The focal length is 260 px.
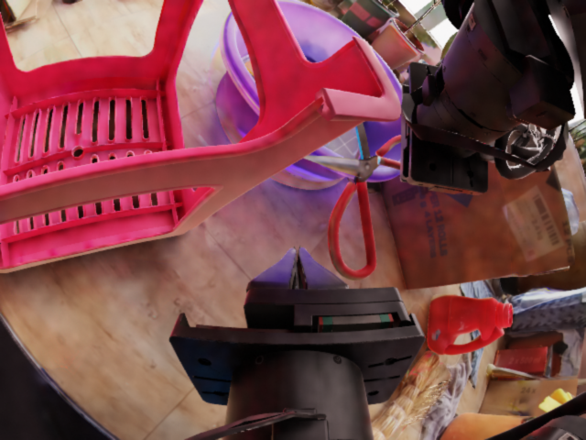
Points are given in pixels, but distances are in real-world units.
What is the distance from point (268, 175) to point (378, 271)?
1.371 ft

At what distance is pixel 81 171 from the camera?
60mm

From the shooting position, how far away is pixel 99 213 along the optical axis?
0.271 metres

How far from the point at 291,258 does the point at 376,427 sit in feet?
1.470

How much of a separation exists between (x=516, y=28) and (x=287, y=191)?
0.387 m

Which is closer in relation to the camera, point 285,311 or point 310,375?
point 310,375

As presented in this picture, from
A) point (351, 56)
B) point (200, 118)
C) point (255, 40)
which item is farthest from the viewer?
point (200, 118)

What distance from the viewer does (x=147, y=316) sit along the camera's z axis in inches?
10.79

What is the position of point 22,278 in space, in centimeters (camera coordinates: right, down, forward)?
(-33.2, 7.1, 19.3)

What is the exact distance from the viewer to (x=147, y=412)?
0.233 m

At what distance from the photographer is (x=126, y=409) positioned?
0.221 m

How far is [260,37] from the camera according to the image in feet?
0.487

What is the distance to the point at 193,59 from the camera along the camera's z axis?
39.7 centimetres

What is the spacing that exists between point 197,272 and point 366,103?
1.003 feet

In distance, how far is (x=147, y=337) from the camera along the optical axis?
266 millimetres

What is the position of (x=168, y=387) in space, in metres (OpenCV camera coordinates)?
(-0.157, 0.212, 0.260)

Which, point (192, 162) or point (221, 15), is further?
point (221, 15)
